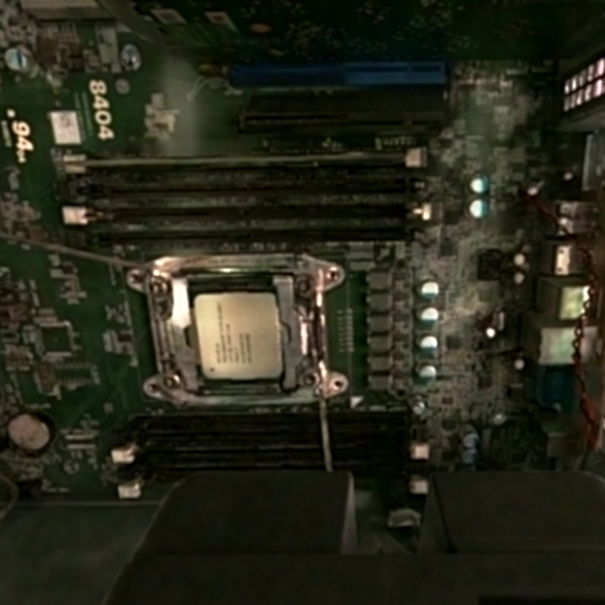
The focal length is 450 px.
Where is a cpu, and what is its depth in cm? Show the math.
Position in the image: (244, 334)
Opposite edges: (185, 333), (284, 333)
Apparent span = 284 - 185 = 99 px
Physical span ≈ 4.8 cm
Depth = focal length · physical span / apparent span = 450 · 4.8 / 99 = 21.8 cm
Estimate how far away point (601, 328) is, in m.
0.190
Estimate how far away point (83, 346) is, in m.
0.225
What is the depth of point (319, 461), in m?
0.236
